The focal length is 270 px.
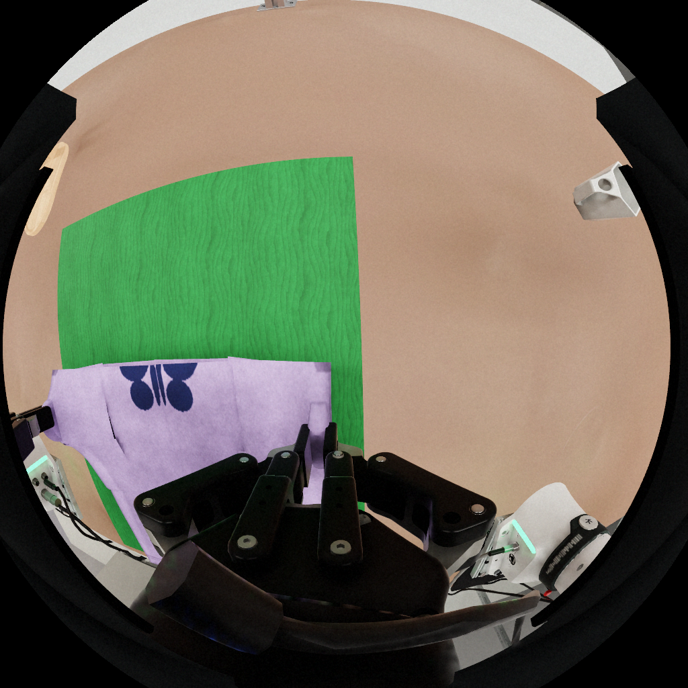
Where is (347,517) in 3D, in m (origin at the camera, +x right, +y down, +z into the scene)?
(0.001, 0.051, 0.070)

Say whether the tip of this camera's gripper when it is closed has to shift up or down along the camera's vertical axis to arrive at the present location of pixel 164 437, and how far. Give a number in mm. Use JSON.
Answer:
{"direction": "down", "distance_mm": 27}

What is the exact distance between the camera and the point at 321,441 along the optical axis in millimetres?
144

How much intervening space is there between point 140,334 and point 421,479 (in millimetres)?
253

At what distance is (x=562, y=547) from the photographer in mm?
212

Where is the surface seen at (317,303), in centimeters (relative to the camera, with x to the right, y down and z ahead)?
(-2.0, -3.1, 20.6)

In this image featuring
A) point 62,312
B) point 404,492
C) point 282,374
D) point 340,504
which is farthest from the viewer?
point 62,312

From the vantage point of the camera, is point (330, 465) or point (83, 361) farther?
point (83, 361)

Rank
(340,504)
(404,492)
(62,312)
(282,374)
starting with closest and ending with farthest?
1. (340,504)
2. (404,492)
3. (282,374)
4. (62,312)

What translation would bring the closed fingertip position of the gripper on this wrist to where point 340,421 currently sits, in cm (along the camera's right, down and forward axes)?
(1.2, 0.6, 5.8)

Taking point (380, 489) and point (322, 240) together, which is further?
point (322, 240)

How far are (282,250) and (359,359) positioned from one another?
104mm

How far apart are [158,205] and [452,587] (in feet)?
2.480

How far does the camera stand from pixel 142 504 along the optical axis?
0.066 metres

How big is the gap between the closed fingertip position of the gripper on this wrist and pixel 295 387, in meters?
0.036

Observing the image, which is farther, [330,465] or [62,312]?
[62,312]

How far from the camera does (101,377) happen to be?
18.8 cm

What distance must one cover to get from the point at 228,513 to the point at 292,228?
0.195m

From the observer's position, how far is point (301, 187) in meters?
0.196

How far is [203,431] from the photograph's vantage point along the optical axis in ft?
0.651

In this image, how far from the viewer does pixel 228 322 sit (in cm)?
20.6

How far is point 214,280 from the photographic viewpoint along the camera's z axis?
202 millimetres

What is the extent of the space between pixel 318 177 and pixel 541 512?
52.4cm

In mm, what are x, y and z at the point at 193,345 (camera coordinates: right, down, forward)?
(-127, 1, 207)

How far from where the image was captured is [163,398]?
0.195 metres

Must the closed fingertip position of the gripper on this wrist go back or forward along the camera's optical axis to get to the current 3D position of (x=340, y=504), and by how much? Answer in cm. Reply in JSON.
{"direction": "back", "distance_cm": 8.3}

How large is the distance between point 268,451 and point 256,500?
123mm
